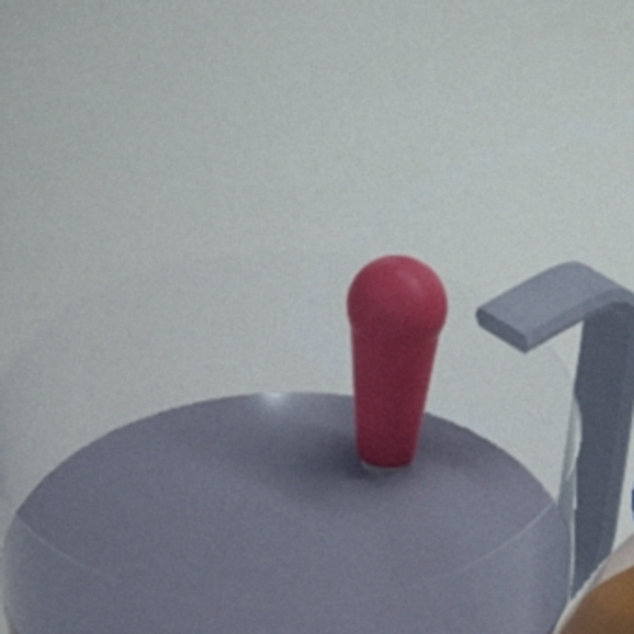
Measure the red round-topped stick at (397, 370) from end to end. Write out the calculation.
Physical size ≈ 3.8 cm
Edge pixels: (397, 255), (397, 473)
Apparent size = 473 - 255 = 218 px
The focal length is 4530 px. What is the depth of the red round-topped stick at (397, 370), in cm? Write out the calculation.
Depth = focal length * physical size / apparent size = 4530 * 3.8 / 218 = 79.0 cm
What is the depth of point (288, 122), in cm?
97.6
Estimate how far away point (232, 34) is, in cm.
100.3
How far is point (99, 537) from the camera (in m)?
0.741
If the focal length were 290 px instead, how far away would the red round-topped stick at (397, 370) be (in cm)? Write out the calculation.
Depth = focal length * physical size / apparent size = 290 * 3.8 / 218 = 5.1 cm
